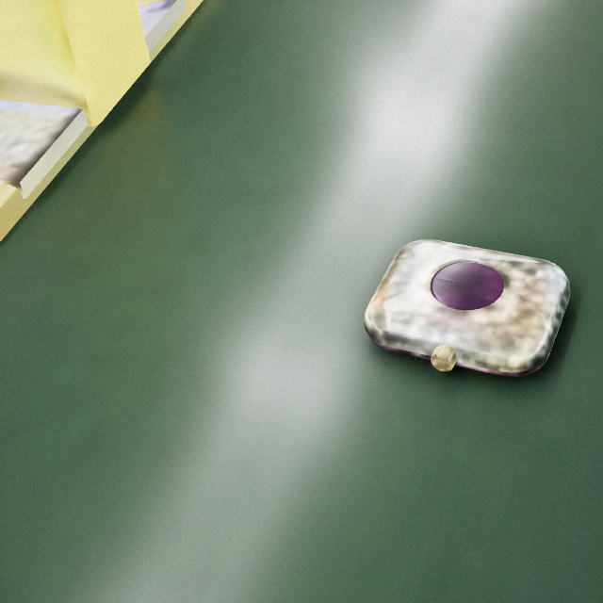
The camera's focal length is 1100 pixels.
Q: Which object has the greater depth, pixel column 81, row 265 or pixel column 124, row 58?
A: Farther: pixel column 124, row 58
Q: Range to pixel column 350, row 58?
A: That's 376 mm.
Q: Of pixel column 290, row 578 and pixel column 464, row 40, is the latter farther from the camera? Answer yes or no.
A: Yes
